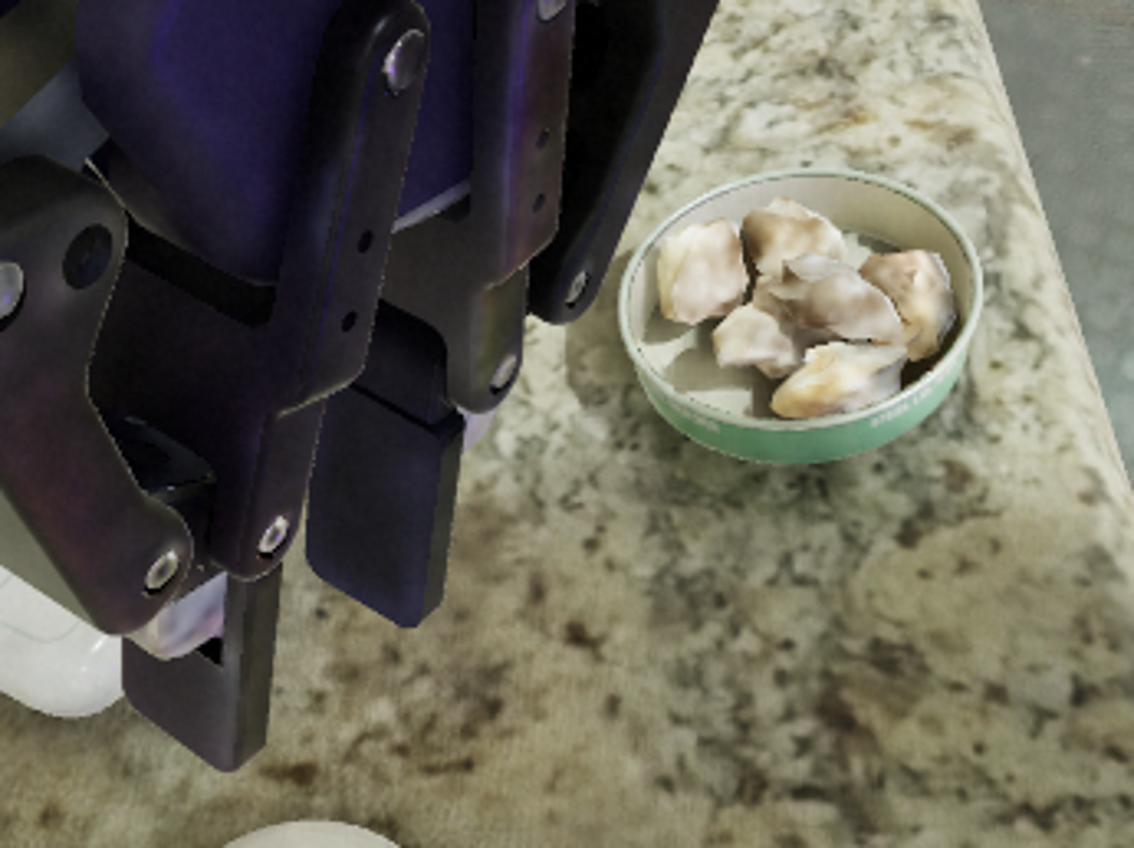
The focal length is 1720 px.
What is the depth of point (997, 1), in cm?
91.1
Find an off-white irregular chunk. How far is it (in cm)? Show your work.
Pixel: (705, 254)
Edge pixels: (692, 226), (708, 314)
Size in pixels = √((708 - 692)² + (314 - 226)²) = 89 px
Physical size ≈ 1.9 cm
Depth = focal length · physical size / size in pixels = 1720 · 1.9 / 89 = 36.7 cm
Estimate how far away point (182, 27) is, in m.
0.144
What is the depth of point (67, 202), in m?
0.141
